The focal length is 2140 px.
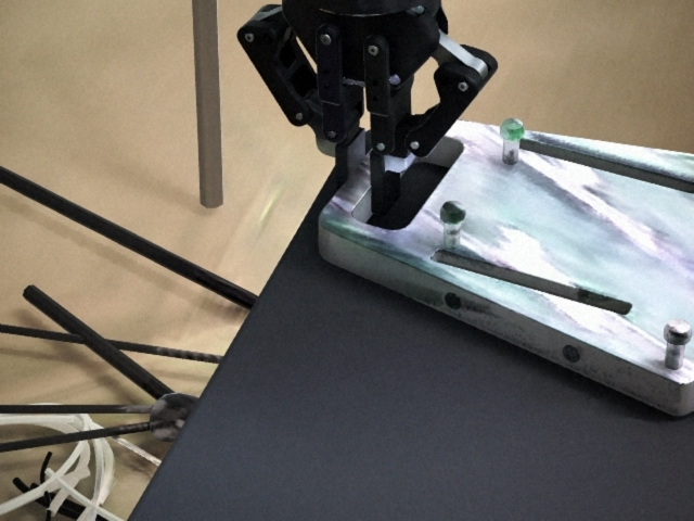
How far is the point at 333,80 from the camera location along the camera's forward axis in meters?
1.05

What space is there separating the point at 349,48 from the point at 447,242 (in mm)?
106

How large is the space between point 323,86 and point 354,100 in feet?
0.08

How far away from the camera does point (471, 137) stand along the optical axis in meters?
1.12

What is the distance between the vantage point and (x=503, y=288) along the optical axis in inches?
40.25

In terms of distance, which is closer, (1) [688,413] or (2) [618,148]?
(1) [688,413]

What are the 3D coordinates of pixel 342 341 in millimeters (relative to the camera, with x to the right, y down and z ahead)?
(-2, 39, 1022)

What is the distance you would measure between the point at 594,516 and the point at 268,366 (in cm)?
17.4

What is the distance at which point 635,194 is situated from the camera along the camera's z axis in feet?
3.56

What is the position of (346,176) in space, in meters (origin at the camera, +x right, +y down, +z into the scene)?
(0.000, -0.043, 1.092)

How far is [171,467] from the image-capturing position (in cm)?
95.1

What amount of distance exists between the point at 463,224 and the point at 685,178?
0.403 ft

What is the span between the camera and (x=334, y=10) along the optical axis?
100.3cm

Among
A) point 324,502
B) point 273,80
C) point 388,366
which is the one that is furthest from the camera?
point 273,80

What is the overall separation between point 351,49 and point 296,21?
31mm

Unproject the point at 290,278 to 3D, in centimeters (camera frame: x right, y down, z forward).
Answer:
(-2.8, 0.9, 105.9)

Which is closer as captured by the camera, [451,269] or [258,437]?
[258,437]

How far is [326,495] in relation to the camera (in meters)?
0.94

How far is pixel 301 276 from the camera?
3.481 feet

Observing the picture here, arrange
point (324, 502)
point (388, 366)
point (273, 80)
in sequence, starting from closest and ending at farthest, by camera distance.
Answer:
point (324, 502) → point (388, 366) → point (273, 80)

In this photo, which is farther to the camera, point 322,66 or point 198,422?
point 322,66

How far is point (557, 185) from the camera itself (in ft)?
3.58

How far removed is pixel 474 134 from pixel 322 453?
0.784 feet
